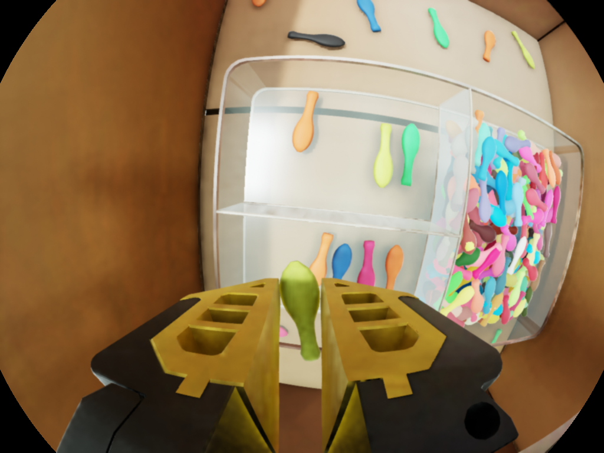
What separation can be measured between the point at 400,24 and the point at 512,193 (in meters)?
0.17

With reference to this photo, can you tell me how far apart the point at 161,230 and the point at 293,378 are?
0.676ft

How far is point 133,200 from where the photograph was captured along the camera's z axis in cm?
11.4

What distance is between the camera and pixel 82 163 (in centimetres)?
7.3

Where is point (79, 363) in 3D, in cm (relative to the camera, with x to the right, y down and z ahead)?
(-11.9, 7.3, 6.5)

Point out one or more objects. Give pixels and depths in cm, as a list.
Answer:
- lime-green balloon [302, 290]: 8.4 cm
- black balloon [331, 42]: 14.3 cm

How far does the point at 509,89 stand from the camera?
0.13 meters

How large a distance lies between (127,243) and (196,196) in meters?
0.08

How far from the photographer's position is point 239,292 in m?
0.07

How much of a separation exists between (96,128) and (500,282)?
0.30 meters

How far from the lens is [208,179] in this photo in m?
0.18

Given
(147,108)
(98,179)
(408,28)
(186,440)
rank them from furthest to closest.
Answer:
(408,28) → (147,108) → (98,179) → (186,440)

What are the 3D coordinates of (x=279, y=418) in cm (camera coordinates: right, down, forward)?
(-2.2, 19.4, 17.5)

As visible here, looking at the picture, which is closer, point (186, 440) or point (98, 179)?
point (186, 440)

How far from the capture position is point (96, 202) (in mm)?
86

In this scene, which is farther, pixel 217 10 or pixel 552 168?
pixel 217 10

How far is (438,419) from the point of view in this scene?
17 mm

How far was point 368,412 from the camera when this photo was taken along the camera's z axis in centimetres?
2.1
